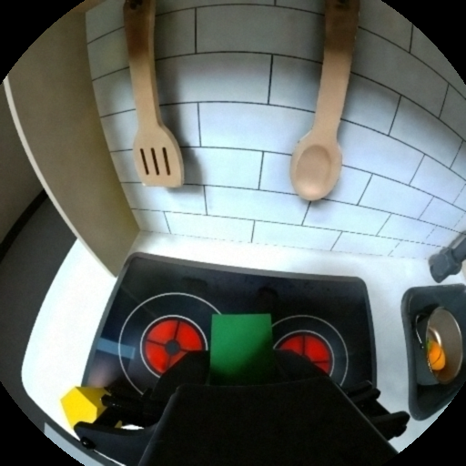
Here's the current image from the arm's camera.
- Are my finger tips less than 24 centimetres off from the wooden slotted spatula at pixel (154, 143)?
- yes
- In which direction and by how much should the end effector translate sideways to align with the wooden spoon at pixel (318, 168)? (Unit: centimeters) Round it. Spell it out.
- right five centimetres
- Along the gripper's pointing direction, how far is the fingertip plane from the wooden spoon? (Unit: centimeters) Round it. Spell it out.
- two centimetres
